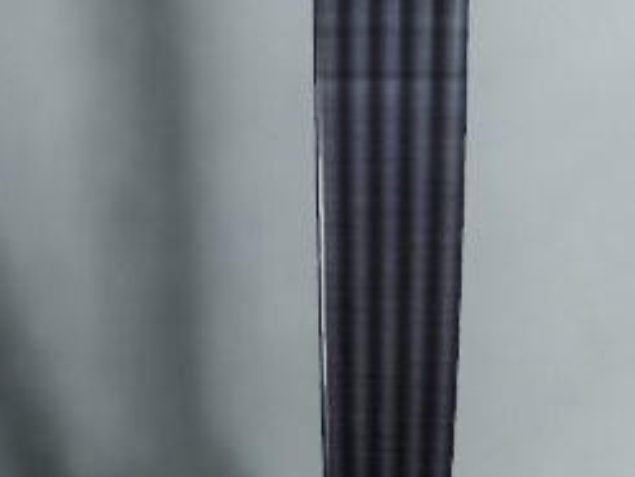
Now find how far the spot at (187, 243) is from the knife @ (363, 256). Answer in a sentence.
Measured point to point, the knife @ (363, 256) and the spot at (187, 243) are 70 millimeters apart.
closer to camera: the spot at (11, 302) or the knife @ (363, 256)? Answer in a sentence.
Weighing the spot at (11, 302) against the knife @ (363, 256) for camera distance, the nearer is the knife @ (363, 256).
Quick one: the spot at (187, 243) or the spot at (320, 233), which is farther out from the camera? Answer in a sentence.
In terms of distance to the camera, between the spot at (320, 233) and the spot at (187, 243) the larger belongs to the spot at (187, 243).
